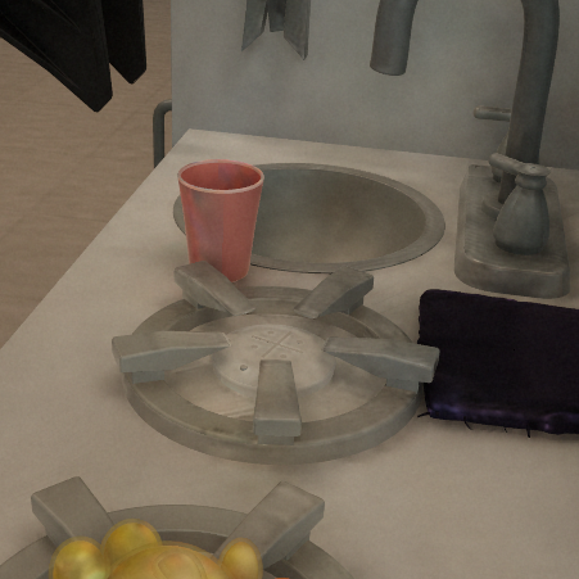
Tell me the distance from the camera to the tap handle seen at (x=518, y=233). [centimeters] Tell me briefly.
51.3 cm.

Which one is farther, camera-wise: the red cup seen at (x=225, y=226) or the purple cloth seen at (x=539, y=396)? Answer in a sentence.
My answer is the red cup.

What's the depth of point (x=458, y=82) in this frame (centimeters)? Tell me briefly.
Roughly 66.8 cm.

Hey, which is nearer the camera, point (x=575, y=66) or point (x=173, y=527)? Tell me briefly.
Point (x=173, y=527), by the look of it.

